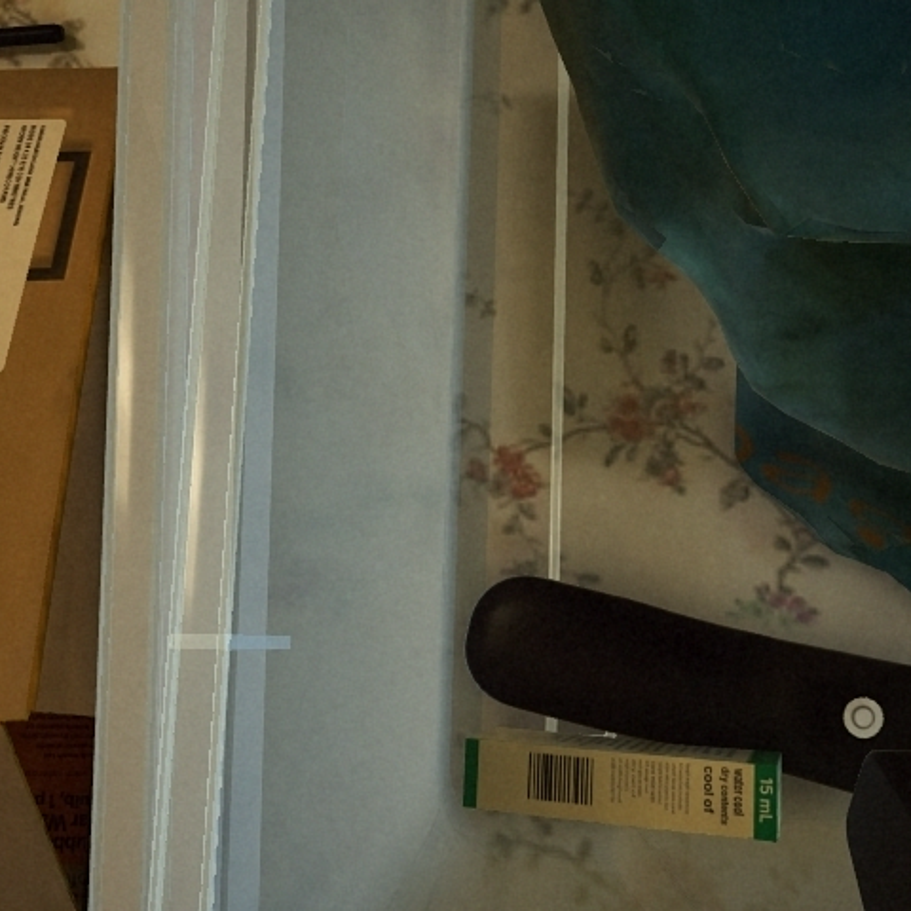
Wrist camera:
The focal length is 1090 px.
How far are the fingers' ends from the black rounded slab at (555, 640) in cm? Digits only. 31.3
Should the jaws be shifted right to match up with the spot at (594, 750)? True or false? true
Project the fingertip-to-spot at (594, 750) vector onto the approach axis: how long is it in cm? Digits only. 19.3
